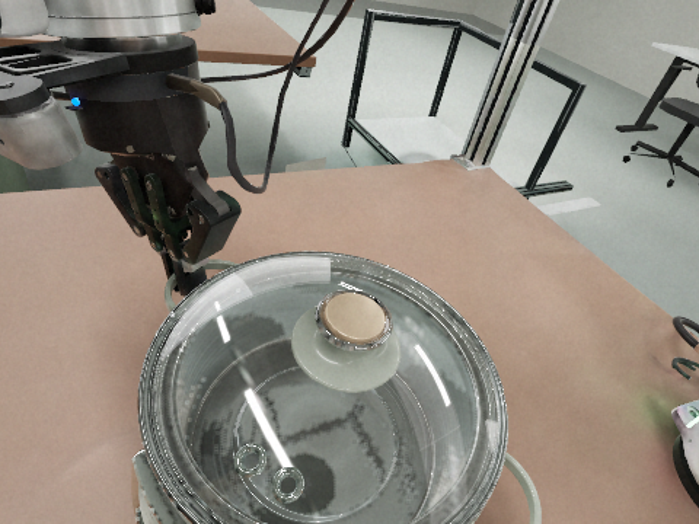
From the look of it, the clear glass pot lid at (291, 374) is 26.2 cm from the camera.
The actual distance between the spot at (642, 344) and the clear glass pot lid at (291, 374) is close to 55.4 cm.
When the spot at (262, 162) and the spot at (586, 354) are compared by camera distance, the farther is the spot at (262, 162).
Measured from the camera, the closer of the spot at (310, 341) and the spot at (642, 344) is the spot at (310, 341).
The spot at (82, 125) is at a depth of 27.5 cm.
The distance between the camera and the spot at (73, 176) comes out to 190.0 cm.
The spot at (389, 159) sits 217.5 cm from the camera.
